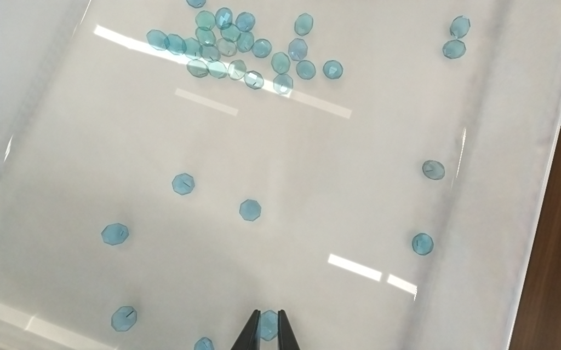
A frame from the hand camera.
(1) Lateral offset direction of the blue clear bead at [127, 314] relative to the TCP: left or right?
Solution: left
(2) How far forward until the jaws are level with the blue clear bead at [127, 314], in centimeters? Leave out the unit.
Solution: 0.7
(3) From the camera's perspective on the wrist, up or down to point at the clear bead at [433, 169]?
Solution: up
